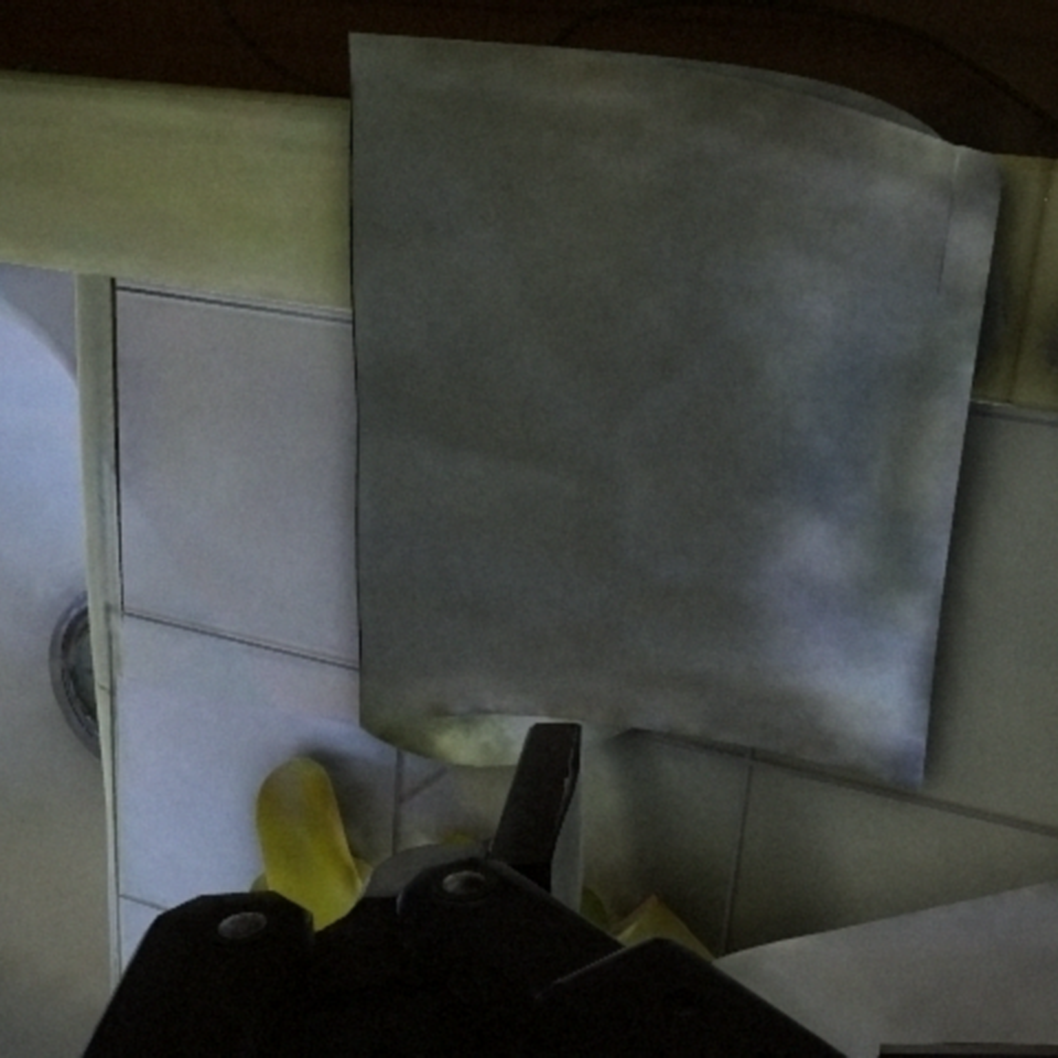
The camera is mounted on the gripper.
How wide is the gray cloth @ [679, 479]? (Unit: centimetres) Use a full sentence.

Edge to edge, the gray cloth @ [679, 479] spans 16.2 cm.

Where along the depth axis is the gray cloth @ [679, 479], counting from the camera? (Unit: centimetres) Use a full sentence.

Relative to the camera, the gray cloth @ [679, 479] sits at a depth of 30.7 cm.

